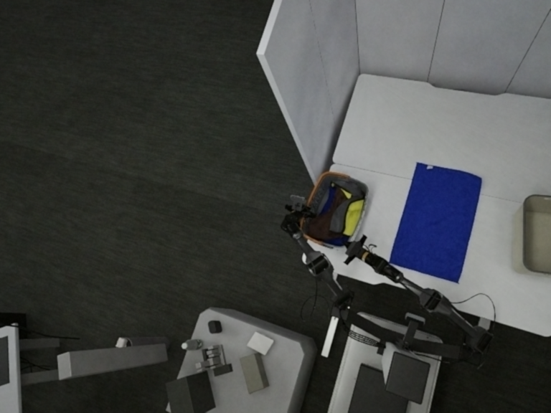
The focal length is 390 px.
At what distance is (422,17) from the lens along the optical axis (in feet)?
6.041

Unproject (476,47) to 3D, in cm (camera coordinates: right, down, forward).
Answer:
(98.7, -78.3, 191.3)

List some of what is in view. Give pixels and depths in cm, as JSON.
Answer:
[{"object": "blue towel", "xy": [438, 199], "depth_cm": 203.0}, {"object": "beige-grey box", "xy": [259, 378], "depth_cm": 209.0}, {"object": "grey yellow cloth", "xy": [340, 215], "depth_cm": 199.8}, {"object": "brown towel", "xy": [318, 225], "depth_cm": 202.8}, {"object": "white wedge-shaped block", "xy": [262, 345], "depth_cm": 221.9}, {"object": "grey perforated basket", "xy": [323, 185], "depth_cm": 209.4}]

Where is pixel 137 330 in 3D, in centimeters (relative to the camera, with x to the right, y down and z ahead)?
(-107.6, 97.0, 302.8)

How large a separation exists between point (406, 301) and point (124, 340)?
1861mm

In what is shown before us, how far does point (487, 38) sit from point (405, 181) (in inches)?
30.40

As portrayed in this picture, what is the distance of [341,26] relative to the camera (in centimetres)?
182.9

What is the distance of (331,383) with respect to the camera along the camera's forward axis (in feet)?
8.491

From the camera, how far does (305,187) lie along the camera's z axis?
303.1 cm

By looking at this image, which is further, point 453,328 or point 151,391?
point 151,391

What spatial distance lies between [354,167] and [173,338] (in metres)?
1.875

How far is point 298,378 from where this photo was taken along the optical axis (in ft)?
7.104

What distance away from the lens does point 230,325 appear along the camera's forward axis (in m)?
2.326

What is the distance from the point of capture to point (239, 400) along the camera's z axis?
7.194 feet

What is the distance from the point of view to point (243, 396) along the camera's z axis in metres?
2.194

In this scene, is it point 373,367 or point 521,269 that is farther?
point 373,367

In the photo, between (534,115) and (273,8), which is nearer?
(273,8)

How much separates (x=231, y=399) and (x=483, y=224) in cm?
165.6
